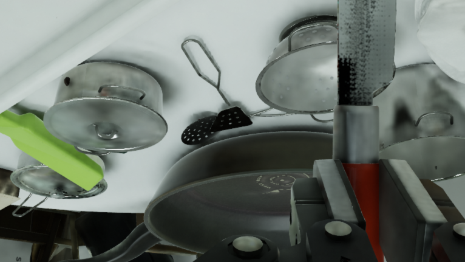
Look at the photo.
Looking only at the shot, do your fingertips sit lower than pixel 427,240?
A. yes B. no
B. no
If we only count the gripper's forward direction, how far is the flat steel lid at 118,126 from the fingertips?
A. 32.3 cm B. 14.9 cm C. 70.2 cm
A. 32.3 cm
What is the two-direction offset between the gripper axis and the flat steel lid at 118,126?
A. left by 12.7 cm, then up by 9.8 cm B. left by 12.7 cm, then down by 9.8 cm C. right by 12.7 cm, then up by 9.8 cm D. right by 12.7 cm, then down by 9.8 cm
B. left by 12.7 cm, then down by 9.8 cm
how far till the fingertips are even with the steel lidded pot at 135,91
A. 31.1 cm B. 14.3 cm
A. 31.1 cm
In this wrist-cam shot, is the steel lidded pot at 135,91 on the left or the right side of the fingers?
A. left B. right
A. left
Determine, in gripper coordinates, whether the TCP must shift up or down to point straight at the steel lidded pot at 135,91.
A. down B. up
A. down
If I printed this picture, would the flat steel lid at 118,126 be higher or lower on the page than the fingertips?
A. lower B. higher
B. higher
